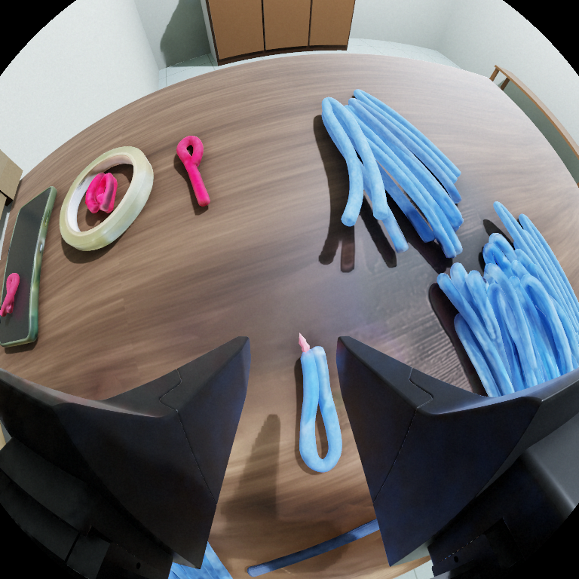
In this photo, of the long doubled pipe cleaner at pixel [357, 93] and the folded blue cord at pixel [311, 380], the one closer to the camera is the folded blue cord.
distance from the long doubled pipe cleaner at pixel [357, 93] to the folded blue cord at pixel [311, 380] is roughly 26 centimeters
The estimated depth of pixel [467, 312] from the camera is 13 centimeters.
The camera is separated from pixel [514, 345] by 12 centimeters.
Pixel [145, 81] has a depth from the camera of 96 centimeters.
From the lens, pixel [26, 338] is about 12 centimeters away.
